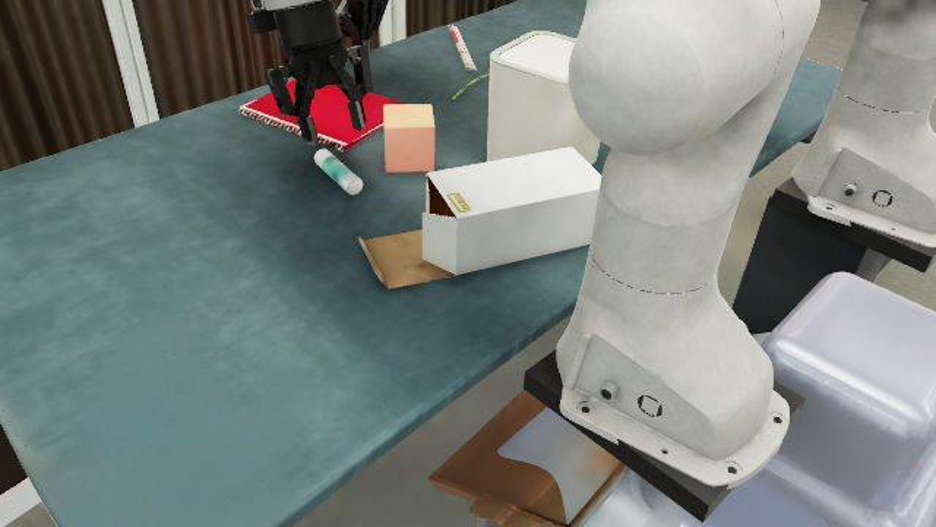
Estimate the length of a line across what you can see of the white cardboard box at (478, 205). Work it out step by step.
Real size ≈ 12.6 cm
Edge pixels: (469, 165), (493, 266)
Apparent size = √((493 − 469)² + (266 − 165)²) = 104 px
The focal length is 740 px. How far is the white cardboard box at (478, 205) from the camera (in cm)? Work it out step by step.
Depth = focal length × real size ÷ apparent size = 740 × 12.6 ÷ 104 = 89.7 cm
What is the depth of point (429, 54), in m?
1.371
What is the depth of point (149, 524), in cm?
59.8
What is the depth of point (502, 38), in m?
1.446
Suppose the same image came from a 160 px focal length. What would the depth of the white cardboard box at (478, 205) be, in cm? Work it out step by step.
Depth = focal length × real size ÷ apparent size = 160 × 12.6 ÷ 104 = 19.4 cm
